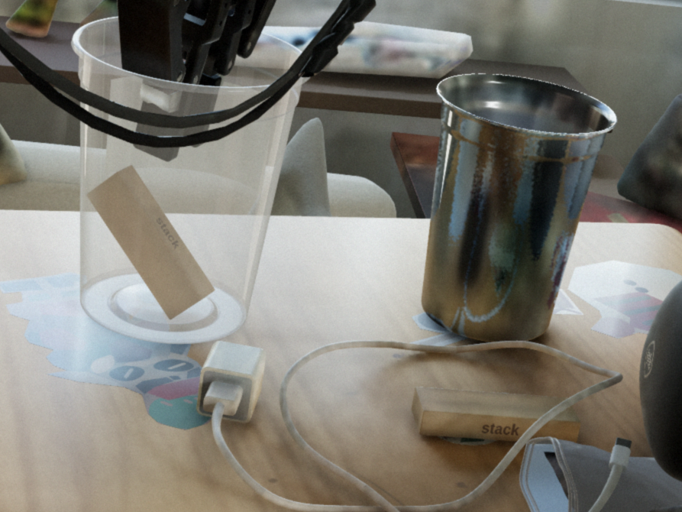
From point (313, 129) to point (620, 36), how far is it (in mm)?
1009

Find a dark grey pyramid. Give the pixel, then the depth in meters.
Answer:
(668, 179), 2.249 meters

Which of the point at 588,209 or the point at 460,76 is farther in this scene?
the point at 588,209

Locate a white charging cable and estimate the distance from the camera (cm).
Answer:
(222, 403), 73.9 cm

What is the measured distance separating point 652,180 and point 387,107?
385 millimetres

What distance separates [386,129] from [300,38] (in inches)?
12.55

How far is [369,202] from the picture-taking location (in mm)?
2006

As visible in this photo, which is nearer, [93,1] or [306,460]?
[306,460]

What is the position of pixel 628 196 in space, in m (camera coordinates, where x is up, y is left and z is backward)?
(0.082, -0.393, -2.307)

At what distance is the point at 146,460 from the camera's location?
0.719 metres

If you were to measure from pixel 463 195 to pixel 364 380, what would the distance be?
10.9cm

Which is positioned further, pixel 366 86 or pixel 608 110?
pixel 366 86

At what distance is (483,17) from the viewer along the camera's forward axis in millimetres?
2620

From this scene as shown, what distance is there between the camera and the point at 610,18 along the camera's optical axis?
2.659 m

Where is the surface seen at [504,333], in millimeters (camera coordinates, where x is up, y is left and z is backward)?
(-40, -85, -876)

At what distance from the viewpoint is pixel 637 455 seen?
0.789m

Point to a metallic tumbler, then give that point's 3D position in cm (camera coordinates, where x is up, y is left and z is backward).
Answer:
[510, 150], at (5.2, -8.4, -83.0)

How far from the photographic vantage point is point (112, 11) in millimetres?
2398

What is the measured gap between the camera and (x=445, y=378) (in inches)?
32.85

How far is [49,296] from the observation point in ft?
2.807
